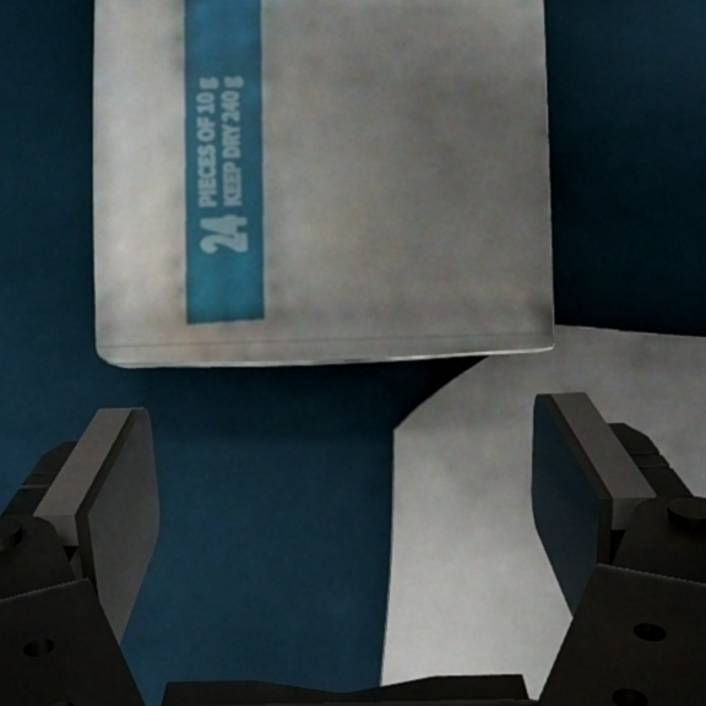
[request] Along the approach vector, what's the offset from the TCP to the surface at [651, 370] (metres)?
[reply] ~0.090 meters
[request] The surface at [651, 370] left of the gripper? Reply YES or NO.
[reply] NO
